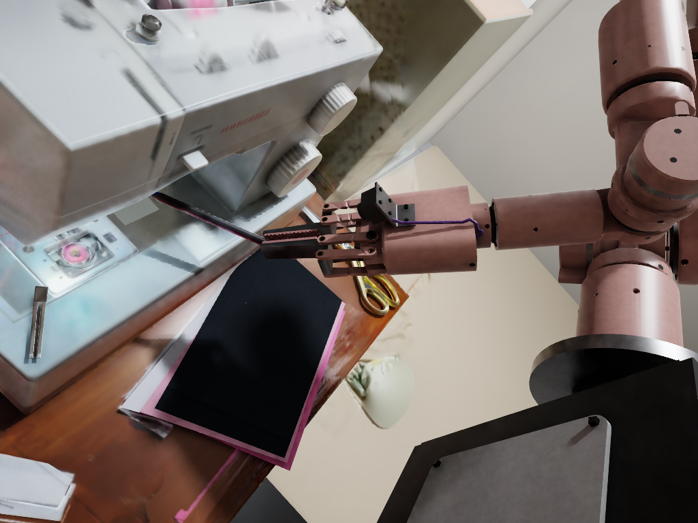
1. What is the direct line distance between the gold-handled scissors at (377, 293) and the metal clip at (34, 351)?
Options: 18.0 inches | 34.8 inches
18.0 inches
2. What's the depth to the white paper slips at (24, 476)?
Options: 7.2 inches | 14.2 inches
14.2 inches
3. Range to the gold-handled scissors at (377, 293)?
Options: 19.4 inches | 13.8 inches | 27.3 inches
27.3 inches
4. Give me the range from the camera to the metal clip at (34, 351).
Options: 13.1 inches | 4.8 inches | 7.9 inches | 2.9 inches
13.1 inches
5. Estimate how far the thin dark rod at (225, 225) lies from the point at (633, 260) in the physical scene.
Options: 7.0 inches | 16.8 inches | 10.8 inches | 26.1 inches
16.8 inches
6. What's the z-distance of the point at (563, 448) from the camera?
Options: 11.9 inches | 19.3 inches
11.9 inches
